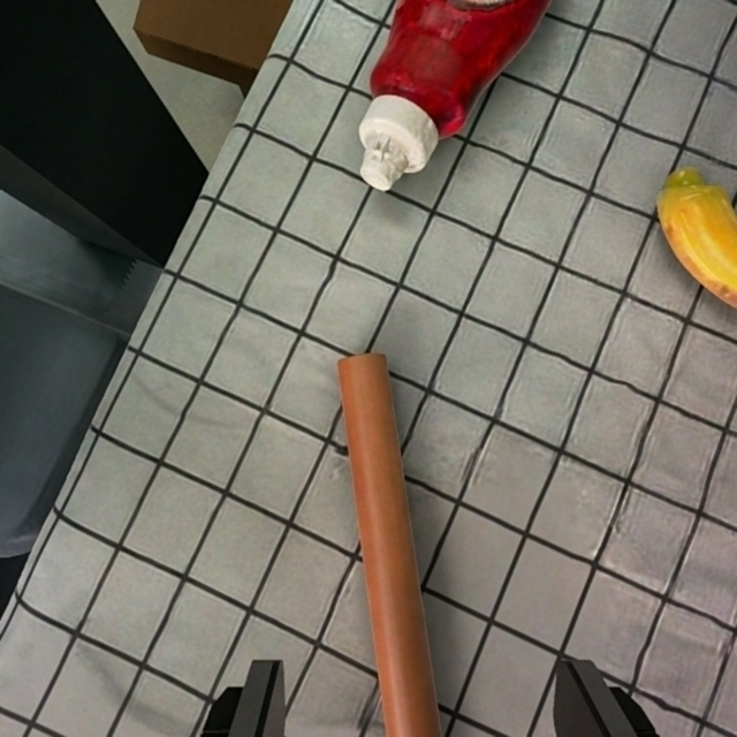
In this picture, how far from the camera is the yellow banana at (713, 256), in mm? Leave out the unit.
241
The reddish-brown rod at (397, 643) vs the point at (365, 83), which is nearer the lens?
reddish-brown rod at (397, 643)
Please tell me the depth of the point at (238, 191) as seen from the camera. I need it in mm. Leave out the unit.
269
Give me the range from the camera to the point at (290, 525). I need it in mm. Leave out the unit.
250
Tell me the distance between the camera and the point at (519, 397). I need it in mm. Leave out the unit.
257
